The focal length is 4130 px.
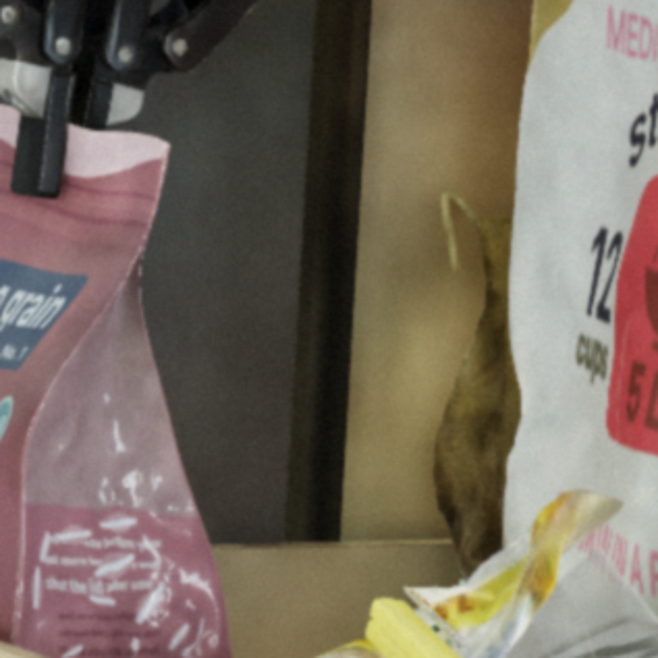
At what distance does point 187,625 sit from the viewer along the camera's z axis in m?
1.175

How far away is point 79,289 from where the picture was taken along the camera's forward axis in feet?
3.848

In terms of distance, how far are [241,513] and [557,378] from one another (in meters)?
0.202

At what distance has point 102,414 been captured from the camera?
1162 mm

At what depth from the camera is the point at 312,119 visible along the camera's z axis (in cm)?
140.2

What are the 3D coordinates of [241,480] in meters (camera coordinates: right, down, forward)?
(-0.029, 0.050, 1.364)

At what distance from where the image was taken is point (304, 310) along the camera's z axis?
1.405 m

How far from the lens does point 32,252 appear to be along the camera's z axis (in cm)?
121.3

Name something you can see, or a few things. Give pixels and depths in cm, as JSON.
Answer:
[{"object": "clipped snack bag", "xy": [563, 640], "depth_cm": 107.7}]

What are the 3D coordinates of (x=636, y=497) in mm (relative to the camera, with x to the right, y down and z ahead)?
(85, 46, 1136)

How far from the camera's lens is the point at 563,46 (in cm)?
118.1

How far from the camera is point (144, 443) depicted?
45.95 inches
